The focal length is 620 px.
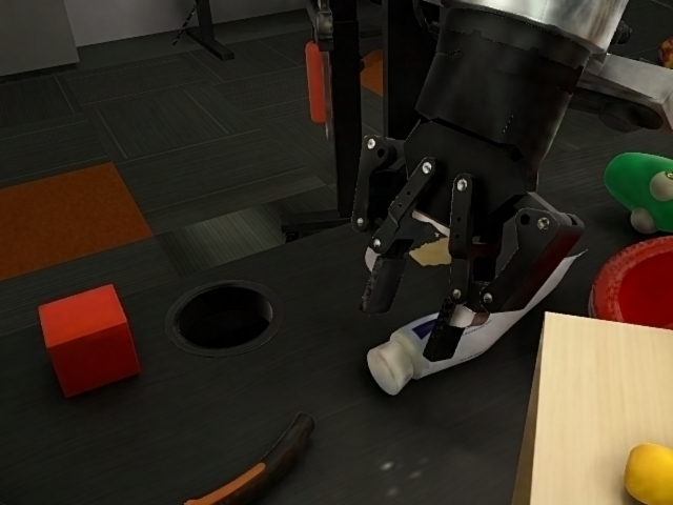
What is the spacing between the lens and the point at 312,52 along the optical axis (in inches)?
29.53

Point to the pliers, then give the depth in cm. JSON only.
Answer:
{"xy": [264, 478], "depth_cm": 32.4}

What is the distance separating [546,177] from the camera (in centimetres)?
60.9

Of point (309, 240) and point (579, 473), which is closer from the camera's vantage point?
point (579, 473)

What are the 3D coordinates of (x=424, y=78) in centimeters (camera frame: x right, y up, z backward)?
(11.4, 22.6, -80.9)

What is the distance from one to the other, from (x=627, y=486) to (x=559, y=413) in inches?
1.24

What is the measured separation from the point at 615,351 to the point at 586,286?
0.268m

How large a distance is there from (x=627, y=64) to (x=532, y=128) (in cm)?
7.9

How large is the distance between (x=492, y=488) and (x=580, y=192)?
13.52 inches

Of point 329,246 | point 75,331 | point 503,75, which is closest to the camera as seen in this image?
point 503,75

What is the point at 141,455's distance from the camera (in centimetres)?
35.7

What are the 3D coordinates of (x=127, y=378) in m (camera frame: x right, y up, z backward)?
(-0.136, -0.082, -0.407)

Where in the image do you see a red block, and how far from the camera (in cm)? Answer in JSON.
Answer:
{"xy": [95, 316], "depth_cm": 39.0}

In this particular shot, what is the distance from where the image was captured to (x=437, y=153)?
0.342 meters

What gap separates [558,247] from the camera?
0.302 metres

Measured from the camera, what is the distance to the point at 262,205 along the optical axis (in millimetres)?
2034

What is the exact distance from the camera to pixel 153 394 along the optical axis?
0.395 meters

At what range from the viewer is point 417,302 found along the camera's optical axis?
0.459m

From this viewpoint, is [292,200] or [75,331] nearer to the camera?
[75,331]
